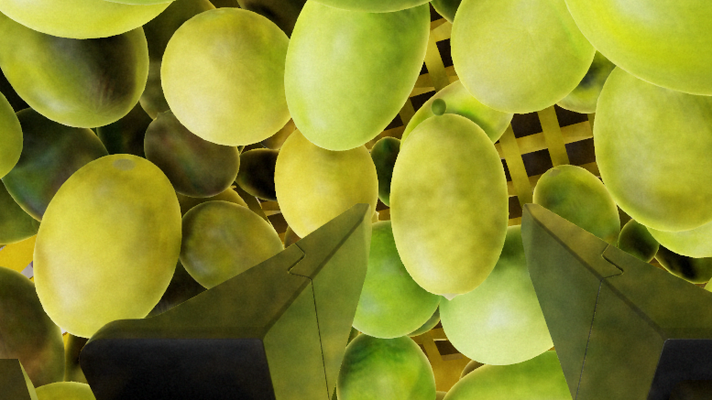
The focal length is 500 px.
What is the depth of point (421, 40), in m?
0.150
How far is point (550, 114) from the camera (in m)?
0.206
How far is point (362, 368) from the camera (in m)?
0.195
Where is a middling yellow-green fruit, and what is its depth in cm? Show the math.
Pixel: (465, 235)
Edges: (449, 113), (449, 300)
Size in the image = 300 - 113 = 187 px
Physical size ≈ 5.6 cm
Distance = focal length · physical size / size in the image = 500 · 5.6 / 187 = 15.0 cm
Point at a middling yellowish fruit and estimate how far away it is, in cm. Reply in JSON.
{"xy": [215, 62], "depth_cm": 14.1}
